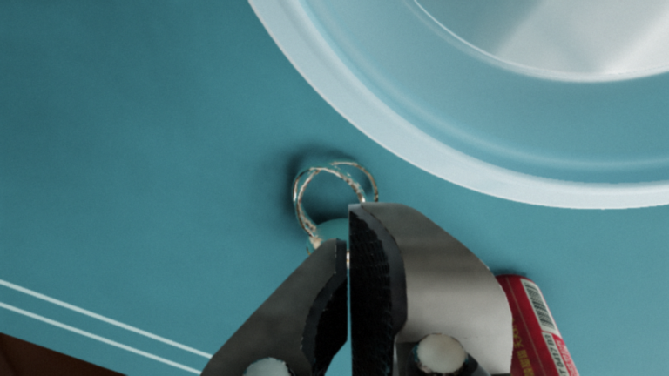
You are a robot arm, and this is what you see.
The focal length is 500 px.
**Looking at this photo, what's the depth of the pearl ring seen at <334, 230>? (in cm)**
Somewhere near 19.1 cm.

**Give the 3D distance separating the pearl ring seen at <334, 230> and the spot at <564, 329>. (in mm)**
Best guess: 131 mm.

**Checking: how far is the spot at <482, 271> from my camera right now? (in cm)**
Depth: 8.3 cm.

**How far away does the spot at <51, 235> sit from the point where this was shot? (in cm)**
Its depth is about 20.8 cm.

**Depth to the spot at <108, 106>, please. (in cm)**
The camera is 17.3 cm from the spot at <108, 106>.

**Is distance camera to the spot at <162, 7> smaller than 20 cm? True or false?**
true

